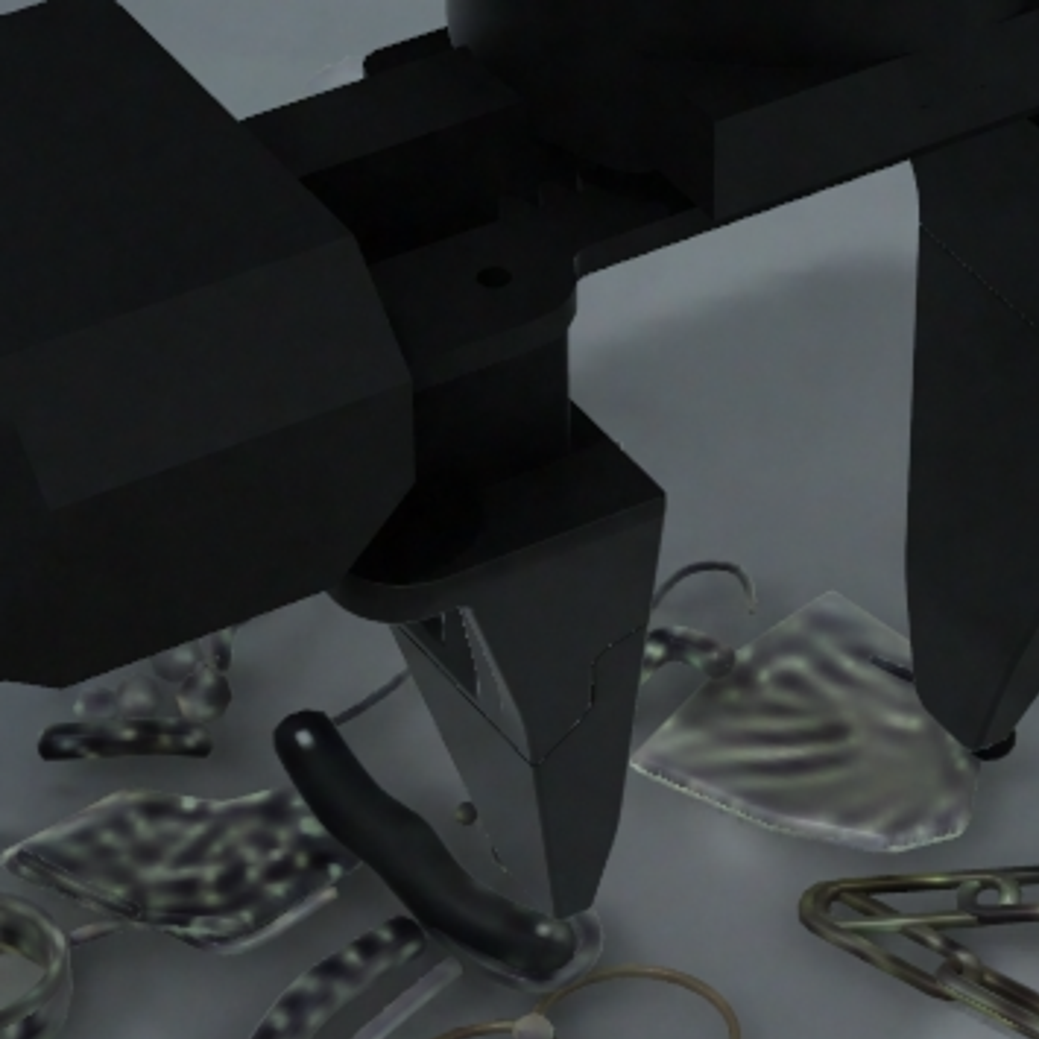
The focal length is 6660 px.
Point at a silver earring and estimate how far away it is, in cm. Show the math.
Pixel: (241, 856)
Edge pixels: (11, 873), (356, 867)
Apparent size = √((356 - 11)² + (873 - 867)²) = 345 px
Physical size ≈ 3.7 cm
Distance = focal length × physical size / apparent size = 6660 × 3.7 / 345 = 71.4 cm
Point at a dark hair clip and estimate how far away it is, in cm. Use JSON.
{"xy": [469, 905], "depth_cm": 69.7}
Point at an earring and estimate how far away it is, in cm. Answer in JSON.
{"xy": [835, 739], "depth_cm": 72.9}
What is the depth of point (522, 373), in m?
0.564
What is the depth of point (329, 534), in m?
0.547
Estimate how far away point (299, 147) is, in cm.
56.2
